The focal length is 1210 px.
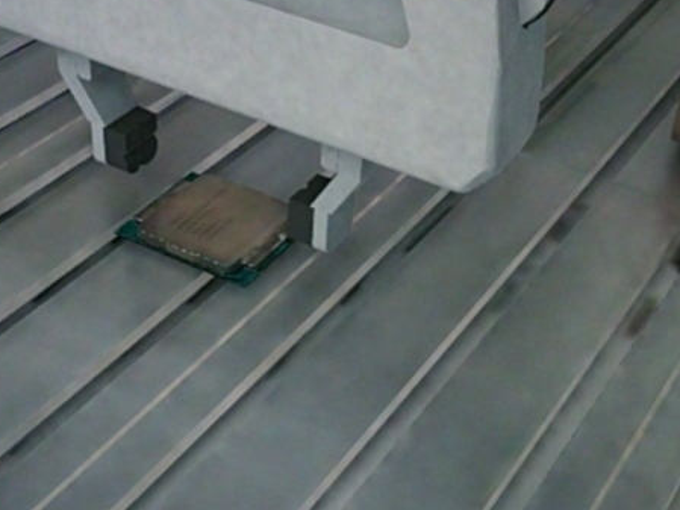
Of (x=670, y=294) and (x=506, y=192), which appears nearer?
(x=670, y=294)

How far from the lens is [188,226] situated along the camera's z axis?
1.328 ft

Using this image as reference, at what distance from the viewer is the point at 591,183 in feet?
1.527

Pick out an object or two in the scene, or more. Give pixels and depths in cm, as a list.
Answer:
- cpu (215, 223): 40.7 cm

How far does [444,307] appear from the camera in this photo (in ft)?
1.268

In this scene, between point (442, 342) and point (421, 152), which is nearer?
point (421, 152)

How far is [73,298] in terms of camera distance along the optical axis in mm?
379

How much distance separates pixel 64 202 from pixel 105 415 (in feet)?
0.353

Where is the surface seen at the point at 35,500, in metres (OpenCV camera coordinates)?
(-0.080, 0.064, 0.313)

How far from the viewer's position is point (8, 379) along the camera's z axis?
348 mm

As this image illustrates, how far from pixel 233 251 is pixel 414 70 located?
10.3 cm

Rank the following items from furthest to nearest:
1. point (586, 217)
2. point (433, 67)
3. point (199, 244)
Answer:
point (586, 217) → point (199, 244) → point (433, 67)

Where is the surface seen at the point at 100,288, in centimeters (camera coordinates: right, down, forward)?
(-7.6, 1.1, 38.4)

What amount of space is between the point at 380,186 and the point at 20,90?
15.2cm

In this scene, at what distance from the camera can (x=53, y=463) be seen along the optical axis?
1.061ft

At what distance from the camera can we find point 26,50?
0.505 meters

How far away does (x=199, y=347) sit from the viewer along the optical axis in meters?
0.364

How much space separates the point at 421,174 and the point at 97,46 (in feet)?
0.372
